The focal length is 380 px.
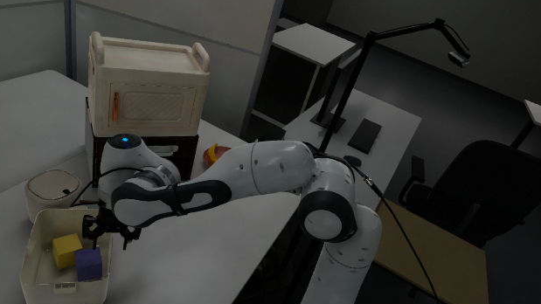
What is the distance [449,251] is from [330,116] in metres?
1.082

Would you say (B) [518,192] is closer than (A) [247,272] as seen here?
No

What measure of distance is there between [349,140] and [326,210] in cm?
161.2

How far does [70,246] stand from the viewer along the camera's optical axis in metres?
1.031

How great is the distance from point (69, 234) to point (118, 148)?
0.454 m

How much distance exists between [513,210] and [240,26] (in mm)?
1689

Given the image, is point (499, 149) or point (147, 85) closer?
point (147, 85)

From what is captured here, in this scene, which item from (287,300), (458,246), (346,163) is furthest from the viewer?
(287,300)

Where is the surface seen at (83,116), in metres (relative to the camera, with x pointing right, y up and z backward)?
(-0.809, 0.153, -1.640)

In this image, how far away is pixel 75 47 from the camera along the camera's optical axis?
2022mm

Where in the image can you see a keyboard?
(366,139)

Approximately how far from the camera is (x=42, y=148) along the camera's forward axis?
1.411 metres

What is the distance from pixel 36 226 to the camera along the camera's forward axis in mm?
992

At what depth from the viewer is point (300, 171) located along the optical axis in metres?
0.723

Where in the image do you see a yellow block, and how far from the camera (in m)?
[63, 249], 1.019 m

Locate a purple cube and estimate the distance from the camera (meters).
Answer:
[85,257], 1.019 meters

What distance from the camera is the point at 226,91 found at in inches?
83.83

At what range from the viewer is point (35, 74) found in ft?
5.920

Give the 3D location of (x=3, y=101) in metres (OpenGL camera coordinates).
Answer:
(-1.106, 0.208, -1.570)

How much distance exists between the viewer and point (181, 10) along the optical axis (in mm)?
1899
